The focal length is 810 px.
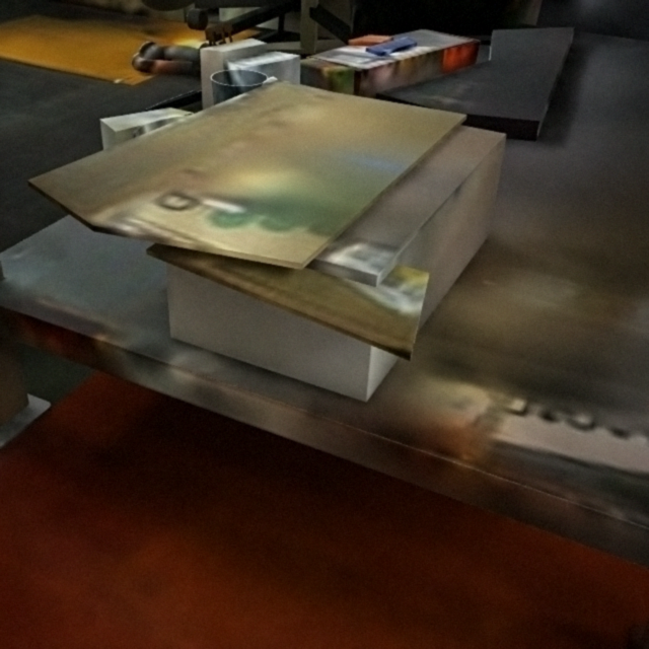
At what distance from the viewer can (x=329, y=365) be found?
635mm

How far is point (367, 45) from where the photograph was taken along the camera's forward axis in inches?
51.22

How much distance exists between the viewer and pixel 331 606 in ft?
2.180

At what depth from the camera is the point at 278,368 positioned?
66.1cm

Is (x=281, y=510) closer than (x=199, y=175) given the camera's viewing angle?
No

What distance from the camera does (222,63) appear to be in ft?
3.550

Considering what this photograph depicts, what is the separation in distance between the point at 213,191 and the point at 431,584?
0.378 m

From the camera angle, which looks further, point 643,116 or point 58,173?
point 643,116

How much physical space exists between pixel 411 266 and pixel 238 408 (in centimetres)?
18.0

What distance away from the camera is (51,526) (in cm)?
72.4

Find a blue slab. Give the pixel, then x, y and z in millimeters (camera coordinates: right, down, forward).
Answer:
(393,44), at (111, -448, 1298)

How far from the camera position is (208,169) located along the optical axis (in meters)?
0.709

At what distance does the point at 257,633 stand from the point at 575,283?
450 millimetres

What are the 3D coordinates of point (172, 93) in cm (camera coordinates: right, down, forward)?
(-33.1, -50.4, 177.3)

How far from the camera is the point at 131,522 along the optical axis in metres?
0.732

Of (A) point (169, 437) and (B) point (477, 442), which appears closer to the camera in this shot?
(B) point (477, 442)

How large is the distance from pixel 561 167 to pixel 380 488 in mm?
533

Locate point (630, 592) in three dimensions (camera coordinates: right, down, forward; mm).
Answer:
(259, 228, 689)

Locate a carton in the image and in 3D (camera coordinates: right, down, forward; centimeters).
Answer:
(358,265), at (2.4, -4.3, 58.5)
